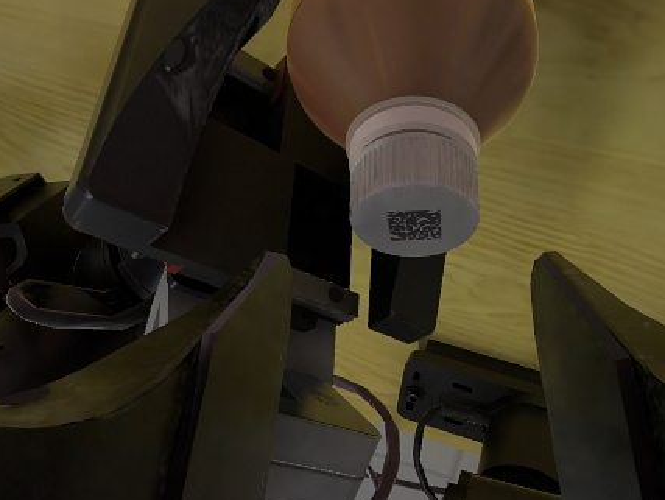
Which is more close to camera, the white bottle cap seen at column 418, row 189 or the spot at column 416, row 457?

white bottle cap seen at column 418, row 189

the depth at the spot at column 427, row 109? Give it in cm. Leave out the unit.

14.1

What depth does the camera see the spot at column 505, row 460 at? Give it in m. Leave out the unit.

0.414

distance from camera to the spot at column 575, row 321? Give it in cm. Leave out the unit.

10.7

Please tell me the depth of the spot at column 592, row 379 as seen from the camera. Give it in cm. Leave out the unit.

9.8

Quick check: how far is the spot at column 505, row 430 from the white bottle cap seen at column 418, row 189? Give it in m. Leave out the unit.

0.347

